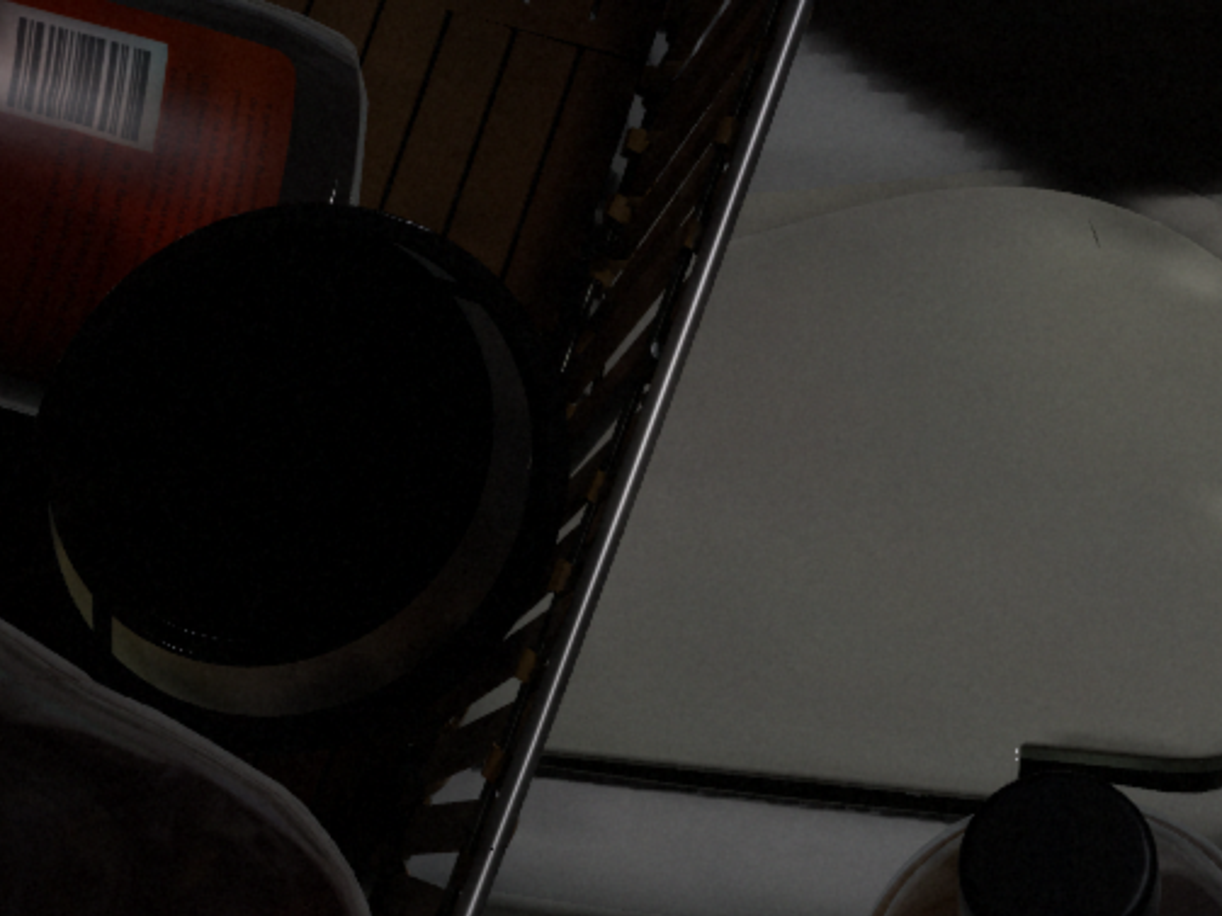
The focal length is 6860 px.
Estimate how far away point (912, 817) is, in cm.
122.4
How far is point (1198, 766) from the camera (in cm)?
121.9
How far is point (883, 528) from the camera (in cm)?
122.9
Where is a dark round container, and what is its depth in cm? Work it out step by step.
Pixel: (402, 409)
Edges: (65, 351), (532, 597)
Apparent span = √((532 - 65)² + (597 - 351)²) = 528 px
Physical span ≈ 8.9 cm
Depth = focal length · physical span / apparent span = 6860 · 8.9 / 528 = 115.6 cm
